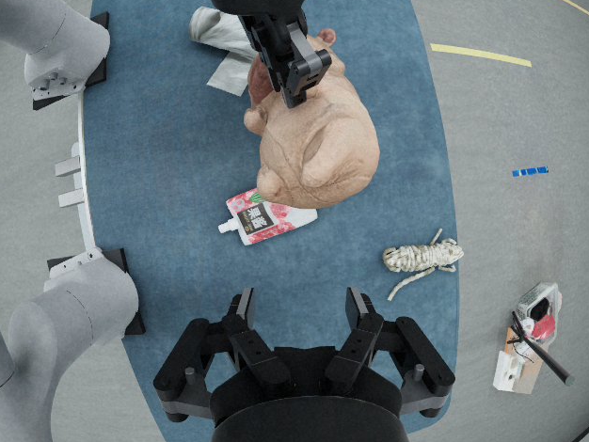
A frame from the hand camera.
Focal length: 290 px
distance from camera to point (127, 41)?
17.4 inches.
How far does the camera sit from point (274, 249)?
19.7 inches.
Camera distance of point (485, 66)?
48.4 inches.
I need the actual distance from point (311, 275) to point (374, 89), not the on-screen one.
13.9 inches.
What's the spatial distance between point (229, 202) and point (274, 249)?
4.4 inches.
